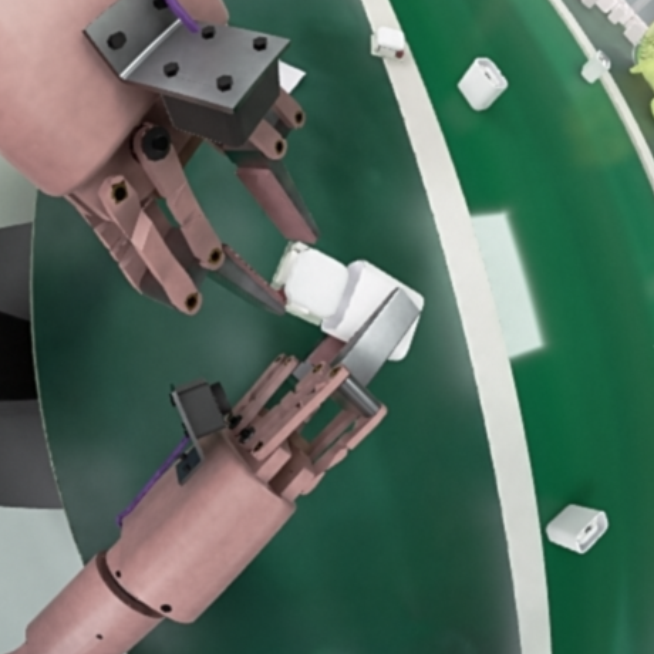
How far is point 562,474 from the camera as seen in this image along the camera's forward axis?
0.330 meters

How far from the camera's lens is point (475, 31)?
39.5 centimetres

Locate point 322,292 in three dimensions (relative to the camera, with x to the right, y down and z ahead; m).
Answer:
(-0.003, -0.018, 0.202)

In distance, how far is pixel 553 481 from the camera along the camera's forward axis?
1.072 ft

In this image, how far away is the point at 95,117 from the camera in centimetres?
7.4

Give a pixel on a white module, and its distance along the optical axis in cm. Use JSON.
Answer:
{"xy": [314, 273], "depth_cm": 20.1}

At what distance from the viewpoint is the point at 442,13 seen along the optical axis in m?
0.388

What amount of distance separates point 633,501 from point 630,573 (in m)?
0.118

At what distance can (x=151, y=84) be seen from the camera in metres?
0.072

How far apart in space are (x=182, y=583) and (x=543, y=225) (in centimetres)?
43.3

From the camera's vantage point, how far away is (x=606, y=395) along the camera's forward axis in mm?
353

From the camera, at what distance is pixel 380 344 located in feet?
0.657

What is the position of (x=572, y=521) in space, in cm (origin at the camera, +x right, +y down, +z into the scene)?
(22.9, 20.4, 29.8)

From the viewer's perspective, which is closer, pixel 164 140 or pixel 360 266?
pixel 164 140

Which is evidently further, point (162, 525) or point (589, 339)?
point (589, 339)

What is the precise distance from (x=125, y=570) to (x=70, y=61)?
18.4cm

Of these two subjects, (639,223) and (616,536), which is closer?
(616,536)

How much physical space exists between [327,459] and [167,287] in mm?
103
